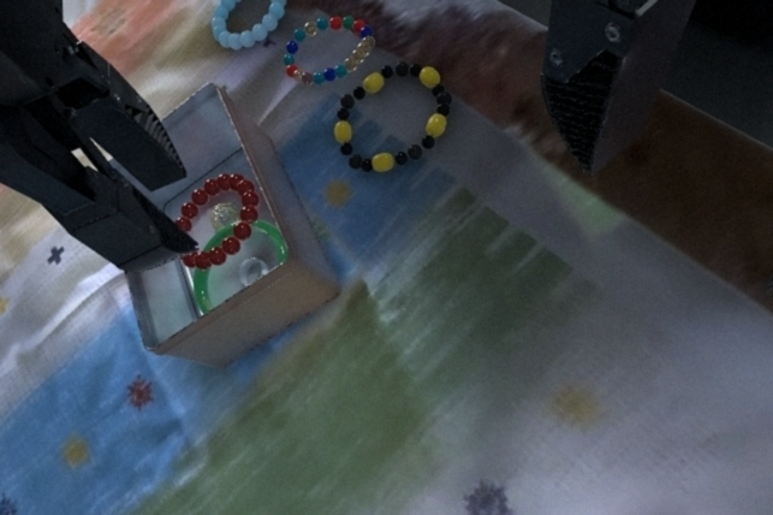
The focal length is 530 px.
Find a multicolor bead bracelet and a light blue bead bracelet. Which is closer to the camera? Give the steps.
Multicolor bead bracelet: at (319, 80), depth ~ 38.3 cm
Light blue bead bracelet: at (256, 34), depth ~ 42.5 cm
Depths: 38.3 < 42.5
Closer to the camera: multicolor bead bracelet
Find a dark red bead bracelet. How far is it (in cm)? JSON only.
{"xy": [203, 260], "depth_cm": 36.0}
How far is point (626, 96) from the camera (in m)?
0.154
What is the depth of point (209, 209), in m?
0.397
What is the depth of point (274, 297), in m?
0.303
